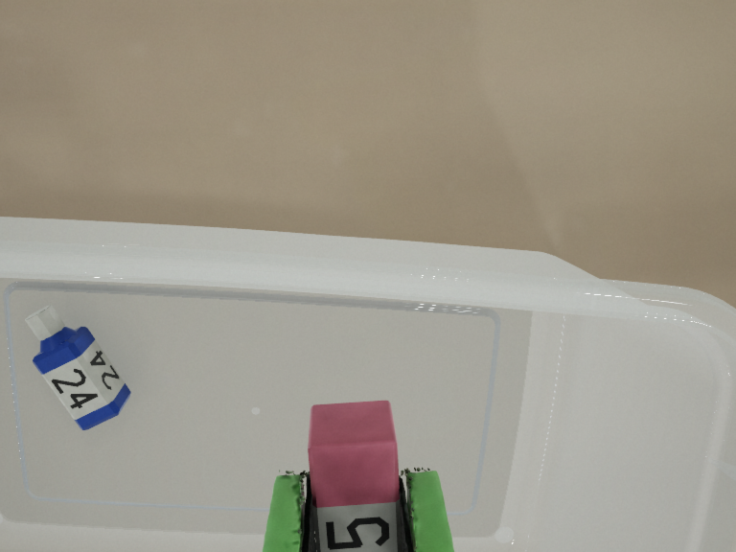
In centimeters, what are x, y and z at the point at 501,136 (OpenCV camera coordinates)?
(5.6, -5.9, 27.8)

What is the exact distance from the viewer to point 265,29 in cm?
26.1

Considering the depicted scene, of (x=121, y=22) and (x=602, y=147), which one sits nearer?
(x=121, y=22)

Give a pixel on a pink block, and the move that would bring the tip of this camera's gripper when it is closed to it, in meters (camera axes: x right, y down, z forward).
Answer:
(351,517), offset (-0.001, -0.003, -0.010)

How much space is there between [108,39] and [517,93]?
0.545 feet

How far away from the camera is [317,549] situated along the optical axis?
5.75 inches

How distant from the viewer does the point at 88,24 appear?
0.258m

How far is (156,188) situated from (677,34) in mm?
224

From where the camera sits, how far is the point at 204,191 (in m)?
0.279

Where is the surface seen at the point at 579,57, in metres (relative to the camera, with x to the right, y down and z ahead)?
(0.087, -0.090, 0.270)

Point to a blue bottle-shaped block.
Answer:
(87, 379)

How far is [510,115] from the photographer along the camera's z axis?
0.904 ft

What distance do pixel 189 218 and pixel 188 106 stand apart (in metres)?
0.046

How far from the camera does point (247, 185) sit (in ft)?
0.917

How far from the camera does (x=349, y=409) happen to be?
0.152 m

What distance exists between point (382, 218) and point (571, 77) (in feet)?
0.320

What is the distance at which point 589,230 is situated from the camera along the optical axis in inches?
11.50
